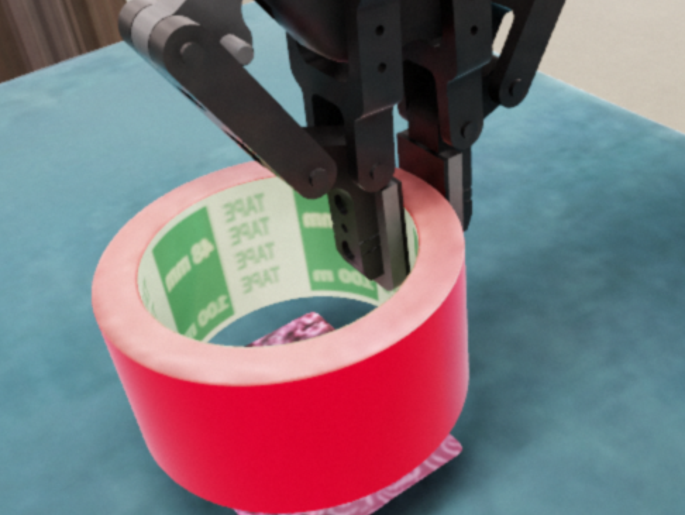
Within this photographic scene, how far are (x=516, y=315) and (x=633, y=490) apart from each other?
0.270 feet

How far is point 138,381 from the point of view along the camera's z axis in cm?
20.4

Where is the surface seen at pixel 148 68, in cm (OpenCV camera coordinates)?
(-11.8, -11.5, 51.7)

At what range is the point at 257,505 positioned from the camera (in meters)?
0.21

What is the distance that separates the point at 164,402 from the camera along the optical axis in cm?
20.2

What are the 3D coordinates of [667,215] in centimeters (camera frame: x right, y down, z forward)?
(13.4, -1.7, 34.0)

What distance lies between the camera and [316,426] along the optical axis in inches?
7.74

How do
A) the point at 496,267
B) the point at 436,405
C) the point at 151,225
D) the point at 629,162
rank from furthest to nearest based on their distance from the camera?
the point at 629,162
the point at 496,267
the point at 151,225
the point at 436,405

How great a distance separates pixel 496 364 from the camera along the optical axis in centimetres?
28.4

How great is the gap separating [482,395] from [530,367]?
0.02 metres

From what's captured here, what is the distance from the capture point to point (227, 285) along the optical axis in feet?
0.89

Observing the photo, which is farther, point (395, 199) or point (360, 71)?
point (395, 199)

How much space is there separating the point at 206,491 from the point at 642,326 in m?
0.16

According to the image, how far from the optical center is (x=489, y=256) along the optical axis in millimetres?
332

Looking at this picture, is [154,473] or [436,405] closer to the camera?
[436,405]

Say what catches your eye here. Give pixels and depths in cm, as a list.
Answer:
- red tape roll [223, 249]: 26.4 cm

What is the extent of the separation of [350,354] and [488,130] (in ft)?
0.81

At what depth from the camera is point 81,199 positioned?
40.2 centimetres
